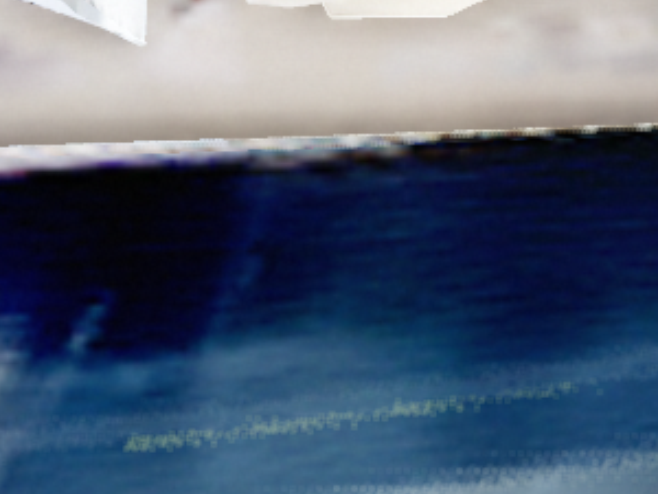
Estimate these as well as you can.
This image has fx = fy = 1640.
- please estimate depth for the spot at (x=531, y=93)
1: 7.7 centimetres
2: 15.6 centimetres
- 2
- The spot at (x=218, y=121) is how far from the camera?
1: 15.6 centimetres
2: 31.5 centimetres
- 1
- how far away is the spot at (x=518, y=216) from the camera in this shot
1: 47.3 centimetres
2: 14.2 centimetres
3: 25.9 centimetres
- 2
